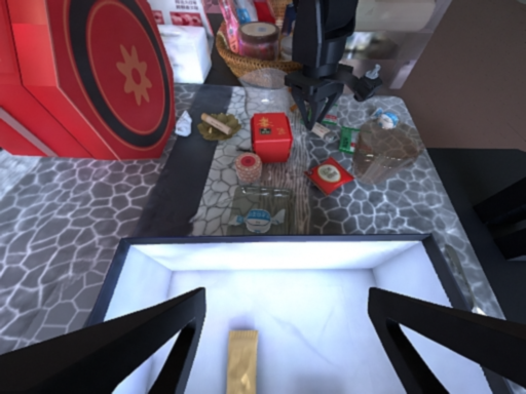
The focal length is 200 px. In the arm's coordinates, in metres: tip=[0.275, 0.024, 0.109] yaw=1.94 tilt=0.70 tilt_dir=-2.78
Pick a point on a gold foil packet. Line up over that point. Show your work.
Gold foil packet: pixel (246, 379)
Going straight down, the gripper lands at: (271, 315)
Error right in the image ≈ -0.028 m
Error up in the image ≈ -0.056 m
Image right, in the arm's axes = (cos(yaw), sin(yaw)) = (cos(1.94), sin(1.94)) = (-0.361, 0.933)
Image up, in the arm's axes = (-sin(yaw), cos(yaw)) = (-0.933, -0.361)
Move = error right · image right + error up · image up = -0.028 · (-0.361, 0.933) + (-0.056) · (-0.933, -0.361) = (0.062, -0.006) m
New position = tip + move = (0.275, 0.024) + (0.062, -0.006) = (0.337, 0.018) m
Distance to move = √(0.062² + (-0.006)²) = 0.062 m
Lined up before the move (within 0.02 m)? 0.062 ≥ 0.02, so no
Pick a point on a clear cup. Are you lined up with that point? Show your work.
Clear cup: pixel (389, 148)
Going straight down, the gripper lands at: (271, 315)
Error right in the image ≈ 0.209 m
Error up in the image ≈ 0.246 m
Image right, in the arm's axes = (cos(yaw), sin(yaw)) = (cos(1.94), sin(1.94)) = (-0.361, 0.933)
Image up, in the arm's axes = (-sin(yaw), cos(yaw)) = (-0.933, -0.361)
Move = error right · image right + error up · image up = 0.209 · (-0.361, 0.933) + 0.246 · (-0.933, -0.361) = (-0.305, 0.106) m
New position = tip + move = (0.275, 0.024) + (-0.305, 0.106) = (-0.030, 0.130) m
Distance to move = √((-0.305)² + 0.106²) = 0.323 m
Lined up (within 0.02 m)? 0.323 ≥ 0.02, so no
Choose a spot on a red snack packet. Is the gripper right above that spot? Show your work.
Red snack packet: pixel (330, 178)
Going straight down, the gripper lands at: (271, 315)
Error right in the image ≈ 0.106 m
Error up in the image ≈ 0.205 m
Image right, in the arm's axes = (cos(yaw), sin(yaw)) = (cos(1.94), sin(1.94)) = (-0.361, 0.933)
Image up, in the arm's axes = (-sin(yaw), cos(yaw)) = (-0.933, -0.361)
Move = error right · image right + error up · image up = 0.106 · (-0.361, 0.933) + 0.205 · (-0.933, -0.361) = (-0.230, 0.025) m
New position = tip + move = (0.275, 0.024) + (-0.230, 0.025) = (0.045, 0.049) m
Distance to move = √((-0.230)² + 0.025²) = 0.231 m
Lined up (within 0.02 m)? 0.231 ≥ 0.02, so no
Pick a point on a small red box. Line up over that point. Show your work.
Small red box: pixel (270, 139)
Going straight down, the gripper lands at: (271, 315)
Error right in the image ≈ 0.002 m
Error up in the image ≈ 0.255 m
Image right, in the arm's axes = (cos(yaw), sin(yaw)) = (cos(1.94), sin(1.94)) = (-0.361, 0.933)
Image up, in the arm's axes = (-sin(yaw), cos(yaw)) = (-0.933, -0.361)
Move = error right · image right + error up · image up = 0.002 · (-0.361, 0.933) + 0.255 · (-0.933, -0.361) = (-0.239, -0.090) m
New position = tip + move = (0.275, 0.024) + (-0.239, -0.090) = (0.036, -0.066) m
Distance to move = √((-0.239)² + (-0.090)²) = 0.255 m
Lined up before the move (within 0.02 m)? 0.255 ≥ 0.02, so no
